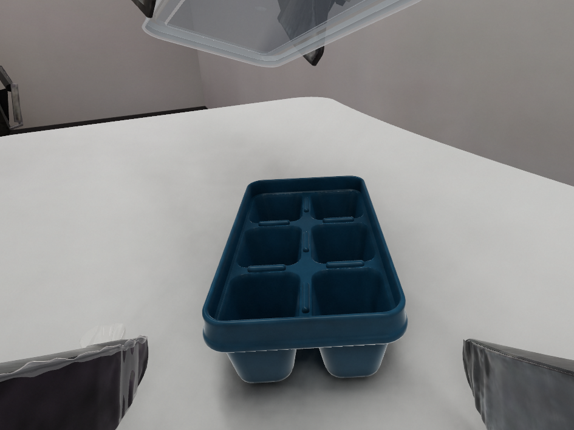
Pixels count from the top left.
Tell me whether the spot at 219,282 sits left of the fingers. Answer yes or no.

yes

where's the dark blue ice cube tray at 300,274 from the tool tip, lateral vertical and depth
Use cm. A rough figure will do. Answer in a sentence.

Measured from the fingertips in the gripper frame, the dark blue ice cube tray at 300,274 lies 0cm to the left, 2cm up and 4cm forward.

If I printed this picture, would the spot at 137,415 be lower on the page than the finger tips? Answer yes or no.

Yes.

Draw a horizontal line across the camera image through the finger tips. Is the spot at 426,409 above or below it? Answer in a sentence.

The spot at 426,409 appears below the finger tips in the camera image.

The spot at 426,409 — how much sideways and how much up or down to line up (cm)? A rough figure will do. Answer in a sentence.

Centering the claw on the spot at 426,409 means moving it 4cm to the right and 2cm down.

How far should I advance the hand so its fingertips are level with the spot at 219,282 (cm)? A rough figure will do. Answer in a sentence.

The gripper's remaining advance to be level with the spot at 219,282 is 3cm.

